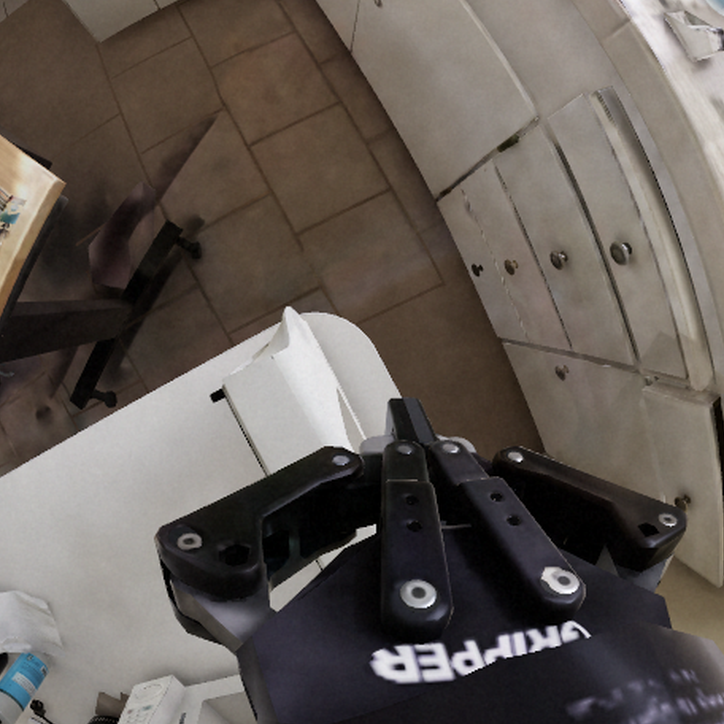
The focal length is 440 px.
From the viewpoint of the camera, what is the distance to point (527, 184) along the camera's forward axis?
2.246 ft

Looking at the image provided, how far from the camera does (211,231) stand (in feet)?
3.826

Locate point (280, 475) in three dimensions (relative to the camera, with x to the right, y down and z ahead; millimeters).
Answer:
(-20, 28, 103)

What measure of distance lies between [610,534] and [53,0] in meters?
2.060

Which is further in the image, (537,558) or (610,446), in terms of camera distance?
(610,446)

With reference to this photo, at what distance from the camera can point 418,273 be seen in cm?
124.9

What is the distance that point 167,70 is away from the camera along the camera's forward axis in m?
1.066

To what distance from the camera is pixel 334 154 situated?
117.1cm

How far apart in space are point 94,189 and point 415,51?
3.370ft

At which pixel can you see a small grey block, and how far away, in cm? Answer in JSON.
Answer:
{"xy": [702, 43], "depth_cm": 26.5}

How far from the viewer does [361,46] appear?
974mm

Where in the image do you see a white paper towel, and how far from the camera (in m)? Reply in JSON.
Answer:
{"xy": [24, 632], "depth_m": 0.504}

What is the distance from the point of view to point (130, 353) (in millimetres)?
1191

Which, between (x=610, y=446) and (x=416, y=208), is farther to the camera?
(x=416, y=208)

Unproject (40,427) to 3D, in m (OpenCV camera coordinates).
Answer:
(-1.081, 0.253, 1.188)

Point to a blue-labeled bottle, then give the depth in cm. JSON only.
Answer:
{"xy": [16, 686], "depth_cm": 42.1}

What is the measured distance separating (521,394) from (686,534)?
0.776 m

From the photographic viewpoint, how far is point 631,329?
609mm

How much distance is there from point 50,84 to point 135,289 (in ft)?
2.950

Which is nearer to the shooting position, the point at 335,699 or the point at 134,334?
the point at 335,699
